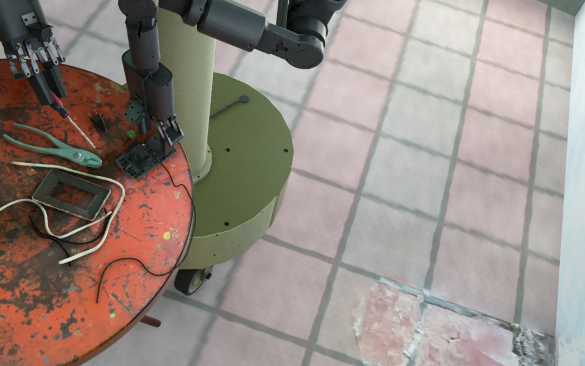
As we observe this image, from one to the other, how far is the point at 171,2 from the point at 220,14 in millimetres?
78

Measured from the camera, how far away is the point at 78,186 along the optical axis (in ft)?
3.994

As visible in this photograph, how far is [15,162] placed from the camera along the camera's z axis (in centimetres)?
122.5

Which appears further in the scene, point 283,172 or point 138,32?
point 283,172

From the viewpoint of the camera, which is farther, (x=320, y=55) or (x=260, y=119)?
(x=260, y=119)

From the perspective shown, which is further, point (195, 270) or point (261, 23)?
point (195, 270)

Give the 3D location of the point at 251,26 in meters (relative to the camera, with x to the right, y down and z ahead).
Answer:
(-0.064, -0.243, 1.031)

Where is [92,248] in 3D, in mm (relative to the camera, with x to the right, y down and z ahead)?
(-346, 113, 1143)

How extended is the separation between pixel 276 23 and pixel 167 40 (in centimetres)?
31.4

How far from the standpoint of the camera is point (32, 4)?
3.663 feet

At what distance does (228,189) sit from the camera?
68.19 inches

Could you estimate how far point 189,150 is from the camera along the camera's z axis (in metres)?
1.625

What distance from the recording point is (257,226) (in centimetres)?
175.7

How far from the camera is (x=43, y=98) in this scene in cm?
115.3

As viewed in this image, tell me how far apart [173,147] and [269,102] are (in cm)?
70.9

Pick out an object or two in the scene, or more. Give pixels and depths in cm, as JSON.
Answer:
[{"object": "dark grey switch faceplate", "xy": [77, 183], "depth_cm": 122.0}, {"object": "slip joint pliers", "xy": [68, 153], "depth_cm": 124.4}, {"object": "cream cable", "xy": [116, 209], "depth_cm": 120.2}, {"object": "long cream cord", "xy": [51, 234], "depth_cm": 115.0}]

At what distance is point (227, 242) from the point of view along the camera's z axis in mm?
1702

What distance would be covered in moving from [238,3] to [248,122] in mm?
851
